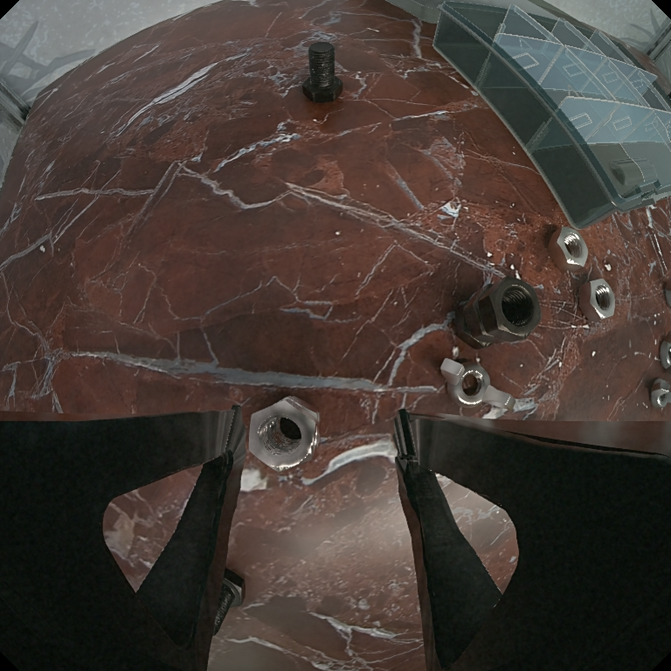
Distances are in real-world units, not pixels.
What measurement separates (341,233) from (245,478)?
0.431 feet

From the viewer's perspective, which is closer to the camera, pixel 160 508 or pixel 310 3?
pixel 160 508

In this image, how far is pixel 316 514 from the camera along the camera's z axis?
13.8cm

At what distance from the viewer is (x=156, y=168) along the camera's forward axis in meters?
0.164

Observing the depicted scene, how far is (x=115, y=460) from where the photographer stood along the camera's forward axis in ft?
0.097

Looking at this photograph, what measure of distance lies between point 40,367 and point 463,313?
25.7cm

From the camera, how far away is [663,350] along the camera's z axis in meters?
0.144

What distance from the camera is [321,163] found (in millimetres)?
163

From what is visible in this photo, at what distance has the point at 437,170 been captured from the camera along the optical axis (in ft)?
0.534

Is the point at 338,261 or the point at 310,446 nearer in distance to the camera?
the point at 310,446

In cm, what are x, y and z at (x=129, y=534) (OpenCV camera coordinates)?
(-12.1, 11.7, 13.3)

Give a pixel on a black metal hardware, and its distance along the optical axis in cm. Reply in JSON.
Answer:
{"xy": [463, 328], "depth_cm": 13.7}

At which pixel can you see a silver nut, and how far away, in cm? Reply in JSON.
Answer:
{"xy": [607, 300], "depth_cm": 14.3}

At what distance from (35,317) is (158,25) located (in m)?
0.344

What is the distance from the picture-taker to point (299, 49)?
18.0 centimetres

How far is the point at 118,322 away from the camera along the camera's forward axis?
15.0cm

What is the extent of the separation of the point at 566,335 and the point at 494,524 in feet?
0.374

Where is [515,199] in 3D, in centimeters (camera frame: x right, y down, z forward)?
(11.0, -8.3, 16.1)

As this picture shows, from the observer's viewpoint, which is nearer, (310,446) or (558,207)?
(310,446)
